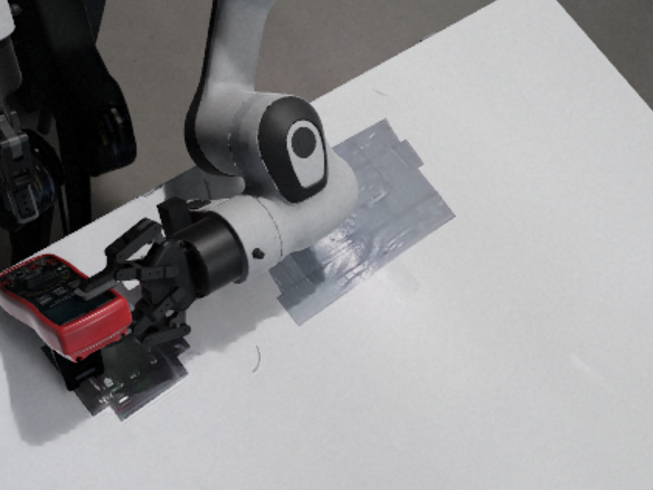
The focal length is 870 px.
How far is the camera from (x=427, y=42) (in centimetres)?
135.2

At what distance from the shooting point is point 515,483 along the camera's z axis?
1.081 meters

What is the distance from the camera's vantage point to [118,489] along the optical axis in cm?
89.3

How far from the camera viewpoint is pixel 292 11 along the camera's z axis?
86.91 inches

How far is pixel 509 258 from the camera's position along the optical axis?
123.2cm

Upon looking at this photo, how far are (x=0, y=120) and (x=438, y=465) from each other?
635 millimetres

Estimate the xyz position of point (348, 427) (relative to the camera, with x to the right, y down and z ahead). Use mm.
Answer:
(25, 215, 1027)

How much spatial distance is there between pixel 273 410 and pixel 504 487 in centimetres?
30.6

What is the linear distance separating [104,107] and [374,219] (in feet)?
1.429

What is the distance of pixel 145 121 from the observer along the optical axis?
1906 millimetres

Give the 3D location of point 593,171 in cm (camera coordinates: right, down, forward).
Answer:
(39.8, -10.9, 136.7)

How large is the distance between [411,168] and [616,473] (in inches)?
19.04

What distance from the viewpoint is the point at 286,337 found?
1047mm

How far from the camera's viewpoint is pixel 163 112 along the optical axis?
193.5 cm

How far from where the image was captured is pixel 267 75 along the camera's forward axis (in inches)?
82.33

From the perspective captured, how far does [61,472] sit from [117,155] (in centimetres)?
55.3

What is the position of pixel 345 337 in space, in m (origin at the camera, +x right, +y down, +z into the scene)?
(0.022, 0.114, 1.078)
